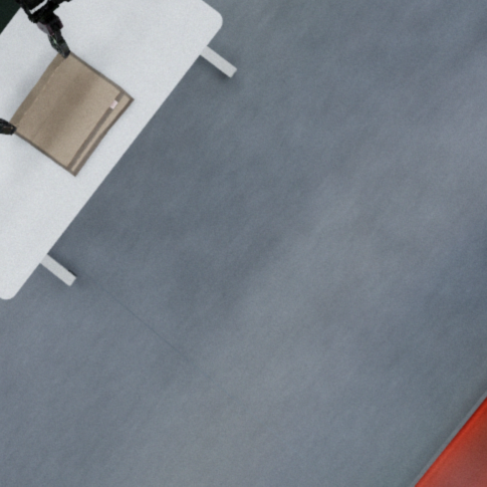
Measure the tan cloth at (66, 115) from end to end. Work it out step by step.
Physical size: about 33.2 cm
Edge pixels: (40, 151), (99, 72)
Apparent size = sqrt((99 - 40)^2 + (151 - 72)^2) = 99 px
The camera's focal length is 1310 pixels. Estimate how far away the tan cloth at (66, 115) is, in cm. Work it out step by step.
Depth = focal length * physical size / apparent size = 1310 * 33.2 / 99 = 439.3 cm
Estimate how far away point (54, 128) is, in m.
4.424
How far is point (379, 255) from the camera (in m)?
5.002
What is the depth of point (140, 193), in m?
5.172
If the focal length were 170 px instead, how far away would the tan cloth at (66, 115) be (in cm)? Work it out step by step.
Depth = focal length * physical size / apparent size = 170 * 33.2 / 99 = 57.0 cm
